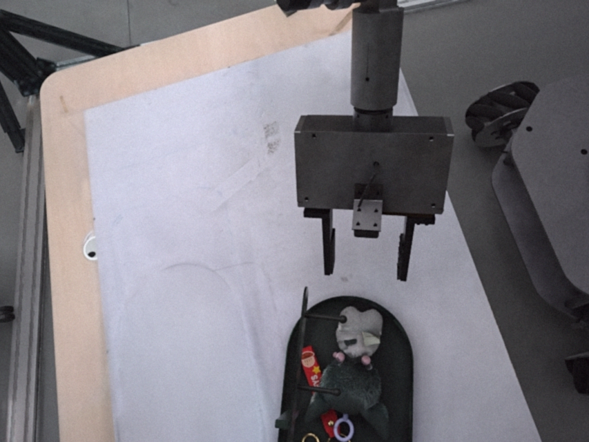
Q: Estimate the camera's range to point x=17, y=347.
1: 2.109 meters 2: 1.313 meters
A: 2: 1.313 meters
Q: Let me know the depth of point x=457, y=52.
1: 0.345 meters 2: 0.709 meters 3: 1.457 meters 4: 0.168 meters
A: 3: 1.457 meters
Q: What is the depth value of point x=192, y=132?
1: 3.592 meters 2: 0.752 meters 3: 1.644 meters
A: 2: 0.752 meters
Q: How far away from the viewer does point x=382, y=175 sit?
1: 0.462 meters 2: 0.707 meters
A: 1: 0.462 meters
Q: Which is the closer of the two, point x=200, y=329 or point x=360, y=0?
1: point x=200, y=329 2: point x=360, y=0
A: 2: point x=360, y=0
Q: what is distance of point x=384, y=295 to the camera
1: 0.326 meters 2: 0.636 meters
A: 2: 0.636 meters
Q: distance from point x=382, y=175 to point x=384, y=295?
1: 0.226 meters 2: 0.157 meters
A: 1: 0.226 meters
